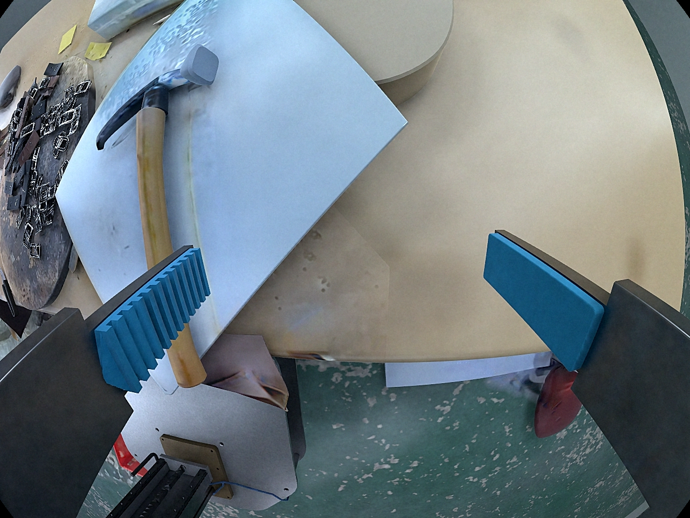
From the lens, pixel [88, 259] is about 20.9cm away.
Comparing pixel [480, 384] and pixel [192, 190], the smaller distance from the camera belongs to pixel [192, 190].
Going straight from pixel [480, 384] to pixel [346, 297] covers 96.6cm.
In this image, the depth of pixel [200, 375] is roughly 18.6cm.
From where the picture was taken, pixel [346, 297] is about 22.2cm away.
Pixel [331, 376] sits 94.0cm from the camera.
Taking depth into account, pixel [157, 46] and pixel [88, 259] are 21.4cm apart.
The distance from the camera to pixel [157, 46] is 17.1cm.
